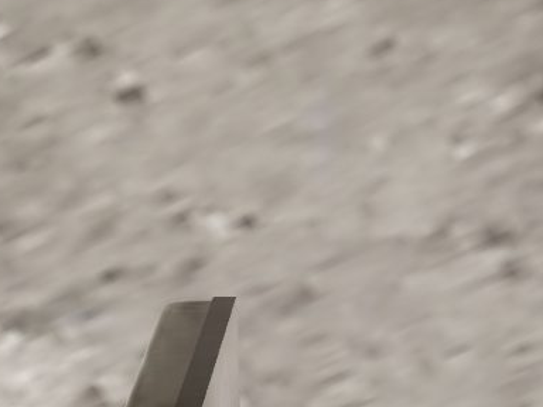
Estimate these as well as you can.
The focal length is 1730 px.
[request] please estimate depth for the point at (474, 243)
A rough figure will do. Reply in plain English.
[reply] Maybe 25cm.
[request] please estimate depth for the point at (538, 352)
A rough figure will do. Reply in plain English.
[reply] Maybe 25cm.
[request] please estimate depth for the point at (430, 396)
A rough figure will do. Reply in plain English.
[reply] Maybe 26cm.
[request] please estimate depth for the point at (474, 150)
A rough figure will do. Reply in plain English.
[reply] Maybe 24cm.
